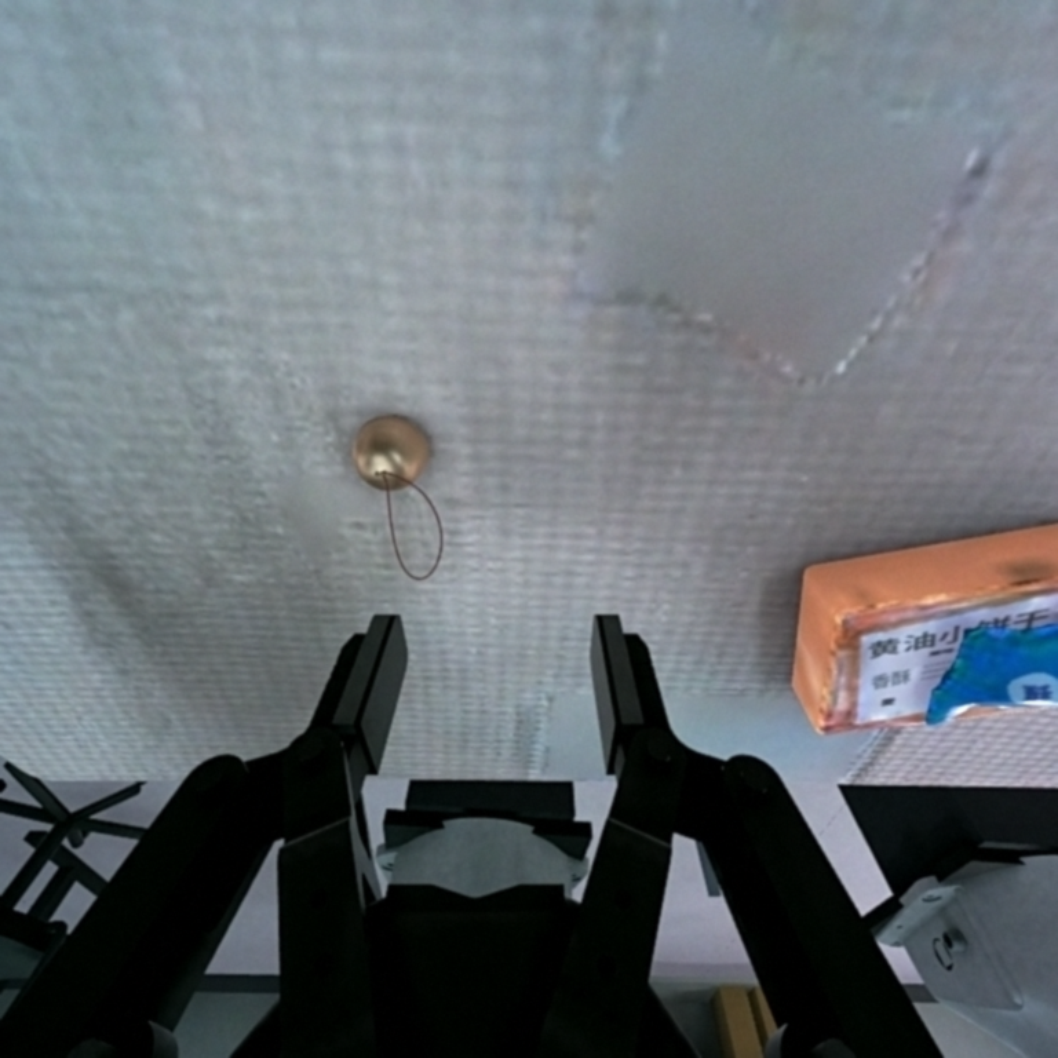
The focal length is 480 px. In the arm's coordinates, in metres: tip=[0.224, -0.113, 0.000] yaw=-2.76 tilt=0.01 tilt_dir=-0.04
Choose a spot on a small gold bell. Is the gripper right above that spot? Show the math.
Small gold bell: pixel (375, 455)
Going straight down, the gripper lands at: (510, 485)
Offset right in the picture ≈ -0.051 m
Offset up in the picture ≈ 0.025 m
Picture right, in the arm's axes = (cos(yaw), sin(yaw)) = (cos(-2.76), sin(-2.76)) = (-0.928, -0.372)
Picture up, in the arm's axes = (-sin(yaw), cos(yaw)) = (0.372, -0.928)
Move = offset right × picture right + offset up × picture up = -0.051 × (-0.928, -0.372) + 0.025 × (0.372, -0.928) = (0.057, -0.004) m
Goal = tip + move = (0.224, -0.113) + (0.057, -0.004) = (0.281, -0.117) m
Length of the move = √(0.057² + (-0.004)²) = 0.057 m
Lined up (within 0.02 m)? 0.057 ≥ 0.02, so no
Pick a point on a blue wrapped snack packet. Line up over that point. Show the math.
Blue wrapped snack packet: pixel (1002, 660)
Going straight down, the gripper lands at: (510, 485)
Offset right in the picture ≈ 0.217 m
Offset up in the picture ≈ -0.059 m
Picture right, in the arm's axes = (cos(yaw), sin(yaw)) = (cos(-2.76), sin(-2.76)) = (-0.928, -0.372)
Picture up, in the arm's axes = (-sin(yaw), cos(yaw)) = (0.372, -0.928)
Move = offset right × picture right + offset up × picture up = 0.217 × (-0.928, -0.372) + (-0.059) × (0.372, -0.928) = (-0.223, -0.026) m
Goal = tip + move = (0.224, -0.113) + (-0.223, -0.026) = (0.001, -0.139) m
Length of the move = √((-0.223)² + (-0.026)²) = 0.225 m
Already lined up (within 0.02 m)? 0.225 ≥ 0.02, so no
